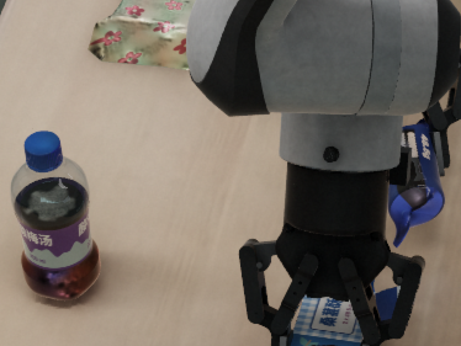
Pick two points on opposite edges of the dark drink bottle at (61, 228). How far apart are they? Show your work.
Physical size ≈ 5.5 cm
Endpoints: (21, 235), (89, 224)
Apparent size = √((89 − 21)² + (235 − 224)²) = 69 px
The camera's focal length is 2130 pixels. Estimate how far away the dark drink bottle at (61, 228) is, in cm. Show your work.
Depth = focal length × physical size ÷ apparent size = 2130 × 5.5 ÷ 69 = 169.8 cm
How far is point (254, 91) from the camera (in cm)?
138.9
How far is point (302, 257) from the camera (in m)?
1.554
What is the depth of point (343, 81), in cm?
139.5
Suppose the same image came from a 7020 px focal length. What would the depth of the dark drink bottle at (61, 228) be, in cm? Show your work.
Depth = focal length × physical size ÷ apparent size = 7020 × 5.5 ÷ 69 = 559.6 cm
